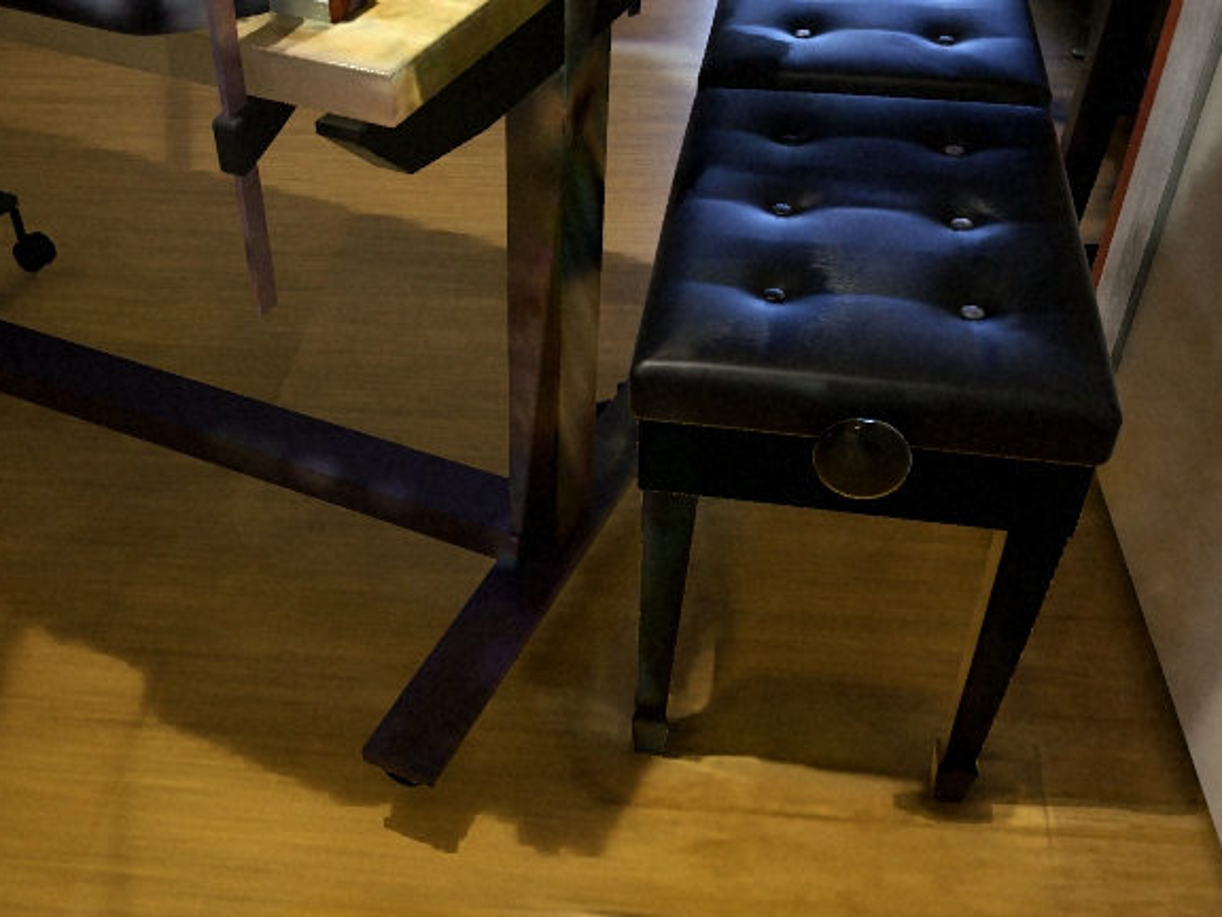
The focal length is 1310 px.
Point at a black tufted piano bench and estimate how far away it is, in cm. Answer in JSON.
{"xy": [836, 249], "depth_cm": 106.3}
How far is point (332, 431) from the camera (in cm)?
144.1
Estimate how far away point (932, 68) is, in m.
1.308
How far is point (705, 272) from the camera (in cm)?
104.5
